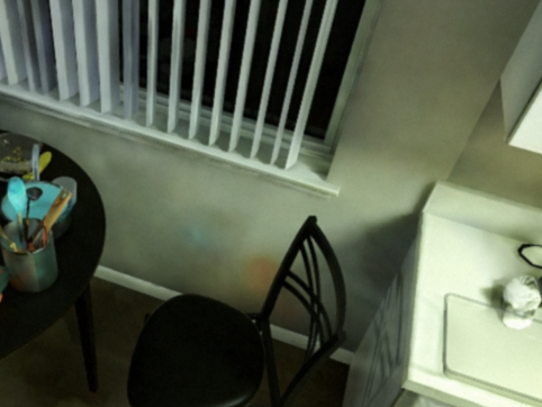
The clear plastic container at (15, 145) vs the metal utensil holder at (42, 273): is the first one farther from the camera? yes
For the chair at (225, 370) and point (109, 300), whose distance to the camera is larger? Point (109, 300) is farther.
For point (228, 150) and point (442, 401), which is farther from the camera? Point (228, 150) is farther.
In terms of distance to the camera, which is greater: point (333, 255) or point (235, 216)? Point (235, 216) is more distant.
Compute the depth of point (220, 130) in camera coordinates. Maybe 1.91 metres.
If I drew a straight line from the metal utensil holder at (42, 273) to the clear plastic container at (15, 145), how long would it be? Roughly 0.66 metres in a straight line.
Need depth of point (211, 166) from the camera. Roughly 1.87 metres.
